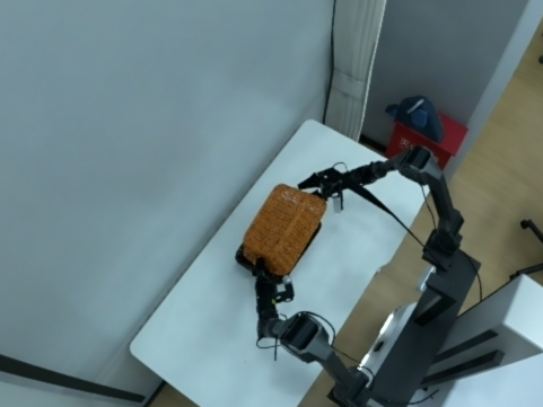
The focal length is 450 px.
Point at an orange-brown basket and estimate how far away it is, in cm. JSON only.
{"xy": [261, 250], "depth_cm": 140.0}
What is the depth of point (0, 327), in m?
0.89
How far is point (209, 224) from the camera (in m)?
1.63
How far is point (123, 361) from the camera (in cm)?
162.5
